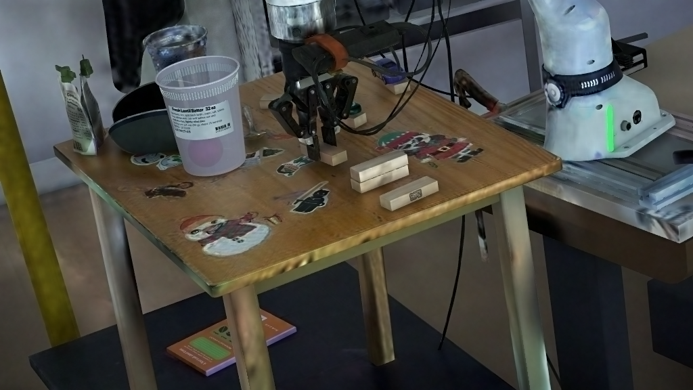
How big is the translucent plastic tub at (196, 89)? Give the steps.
Physical size ≈ 17.0 cm
Opposite edges: (196, 57), (204, 176)
Size in the image = sqrt((204 - 196)^2 + (176 - 57)^2) = 119 px
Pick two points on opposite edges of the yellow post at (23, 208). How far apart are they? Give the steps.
Physical size ≈ 6.2 cm
Opposite edges: (10, 213), (40, 204)
Size in the image = sqrt((40 - 10)^2 + (213 - 204)^2) = 31 px
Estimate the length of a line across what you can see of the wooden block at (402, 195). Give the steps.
Physical size ≈ 8.0 cm
Opposite edges: (381, 205), (437, 181)
Size in the image = sqrt((437 - 381)^2 + (205 - 181)^2) = 61 px
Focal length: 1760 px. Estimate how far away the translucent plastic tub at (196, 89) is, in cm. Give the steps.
Depth = focal length * physical size / size in the image = 1760 * 17.0 / 119 = 251.4 cm
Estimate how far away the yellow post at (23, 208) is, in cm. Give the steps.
Depth = focal length * physical size / size in the image = 1760 * 6.2 / 31 = 352.0 cm
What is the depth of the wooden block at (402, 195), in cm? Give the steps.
Depth = focal length * physical size / size in the image = 1760 * 8.0 / 61 = 230.8 cm
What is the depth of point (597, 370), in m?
2.986
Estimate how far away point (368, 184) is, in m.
2.301
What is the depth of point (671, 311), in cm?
336.0
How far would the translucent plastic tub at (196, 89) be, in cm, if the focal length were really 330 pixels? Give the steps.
Depth = focal length * physical size / size in the image = 330 * 17.0 / 119 = 47.1 cm
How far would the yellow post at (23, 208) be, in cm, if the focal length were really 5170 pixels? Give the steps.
Depth = focal length * physical size / size in the image = 5170 * 6.2 / 31 = 1034.0 cm
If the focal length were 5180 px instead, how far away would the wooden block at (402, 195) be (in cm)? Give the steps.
Depth = focal length * physical size / size in the image = 5180 * 8.0 / 61 = 679.3 cm
